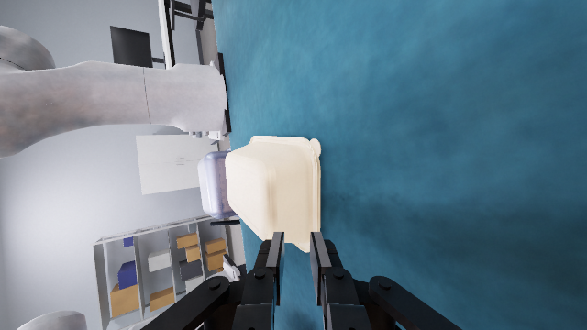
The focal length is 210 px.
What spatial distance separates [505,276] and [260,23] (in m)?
0.334

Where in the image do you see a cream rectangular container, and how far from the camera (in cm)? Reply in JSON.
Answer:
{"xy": [269, 170], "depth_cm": 19.4}

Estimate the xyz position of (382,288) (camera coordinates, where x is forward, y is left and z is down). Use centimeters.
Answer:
(8.4, -3.7, 5.0)

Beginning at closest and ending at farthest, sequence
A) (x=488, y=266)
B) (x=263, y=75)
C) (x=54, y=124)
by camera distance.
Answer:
(x=488, y=266) → (x=263, y=75) → (x=54, y=124)

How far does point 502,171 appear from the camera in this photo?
0.302 feet

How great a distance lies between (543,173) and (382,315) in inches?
3.37

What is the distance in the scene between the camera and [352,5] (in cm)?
15.0

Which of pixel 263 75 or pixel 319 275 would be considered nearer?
pixel 319 275

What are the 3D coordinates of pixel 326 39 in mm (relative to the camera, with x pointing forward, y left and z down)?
(177, -28, -107)

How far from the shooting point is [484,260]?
0.100 m

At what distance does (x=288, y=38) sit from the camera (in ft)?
0.738

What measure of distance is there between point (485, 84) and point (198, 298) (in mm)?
153

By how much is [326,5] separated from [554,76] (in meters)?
0.156

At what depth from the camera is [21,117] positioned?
0.281 meters

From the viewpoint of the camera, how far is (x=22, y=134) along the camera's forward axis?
286 millimetres

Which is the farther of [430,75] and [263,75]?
[263,75]

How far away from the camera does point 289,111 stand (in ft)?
0.781

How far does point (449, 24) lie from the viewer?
0.103 m
